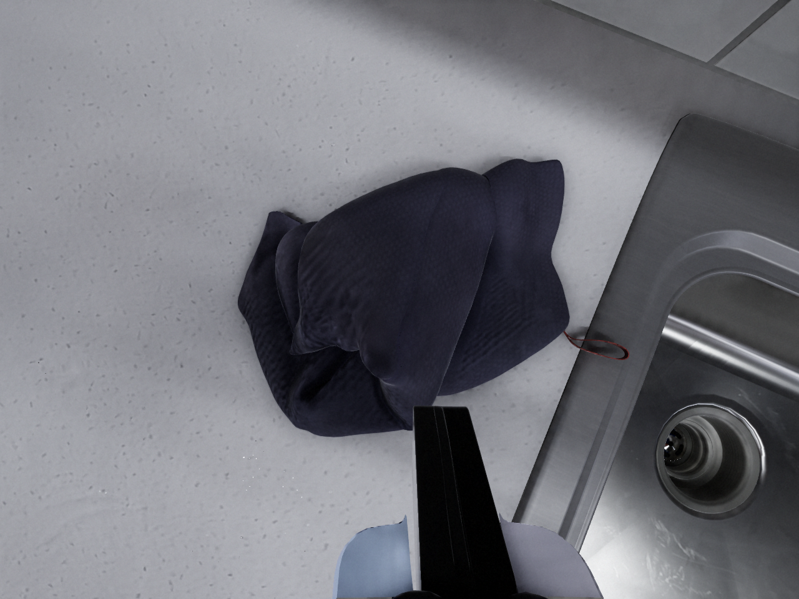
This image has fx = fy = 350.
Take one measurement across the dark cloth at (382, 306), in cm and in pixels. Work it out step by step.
True span: about 20.7 cm
Opposite edges: (254, 350), (552, 249)
Span in the image = sqrt((552 - 254)^2 + (350 - 249)^2) = 315 px
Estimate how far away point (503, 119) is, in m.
0.258
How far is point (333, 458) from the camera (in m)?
0.236
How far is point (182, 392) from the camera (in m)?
0.239
